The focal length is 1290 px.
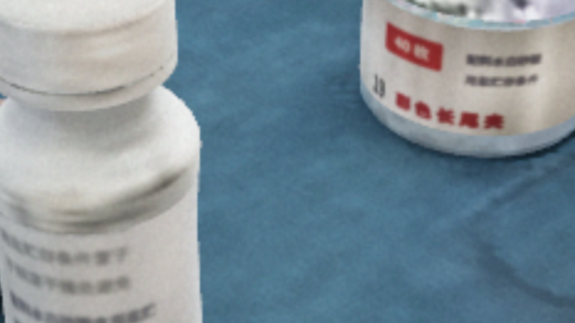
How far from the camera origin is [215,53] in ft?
1.84

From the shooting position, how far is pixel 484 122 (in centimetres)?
48.5

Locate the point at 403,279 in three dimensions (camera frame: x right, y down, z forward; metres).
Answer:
(0.039, 0.040, 0.440)

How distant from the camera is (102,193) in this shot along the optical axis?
0.875ft

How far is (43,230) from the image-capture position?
0.27 meters

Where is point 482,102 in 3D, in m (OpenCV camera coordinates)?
(0.073, -0.022, 0.480)

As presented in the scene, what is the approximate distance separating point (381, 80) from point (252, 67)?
0.240 feet

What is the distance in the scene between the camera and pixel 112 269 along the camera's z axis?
0.915 ft

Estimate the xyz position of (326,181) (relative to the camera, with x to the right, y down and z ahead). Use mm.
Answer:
(15, 7, 486)

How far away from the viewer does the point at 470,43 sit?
0.47 meters

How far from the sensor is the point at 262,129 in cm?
51.4

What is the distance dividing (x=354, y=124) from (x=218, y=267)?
0.336 ft

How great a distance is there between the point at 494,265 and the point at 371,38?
106 millimetres

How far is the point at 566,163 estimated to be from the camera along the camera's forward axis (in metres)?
0.50

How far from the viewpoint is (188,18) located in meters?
0.59

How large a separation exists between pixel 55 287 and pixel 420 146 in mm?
248

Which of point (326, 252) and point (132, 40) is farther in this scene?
point (326, 252)
